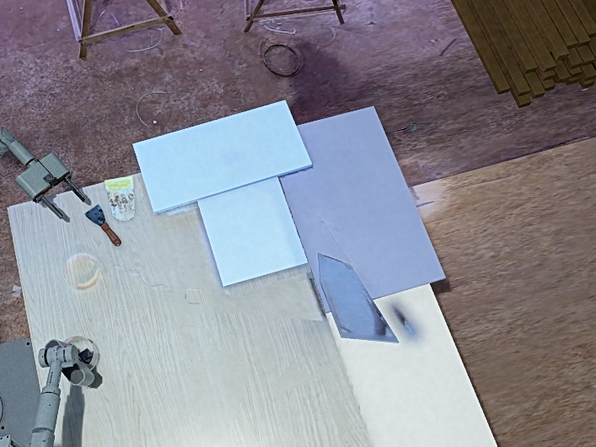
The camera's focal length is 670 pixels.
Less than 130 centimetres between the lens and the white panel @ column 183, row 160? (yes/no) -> No.
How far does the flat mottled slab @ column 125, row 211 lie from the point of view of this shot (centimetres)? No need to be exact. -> 236 centimetres.
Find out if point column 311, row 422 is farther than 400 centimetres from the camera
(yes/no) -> No.
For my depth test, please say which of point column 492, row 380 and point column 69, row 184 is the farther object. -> Point column 492, row 380.
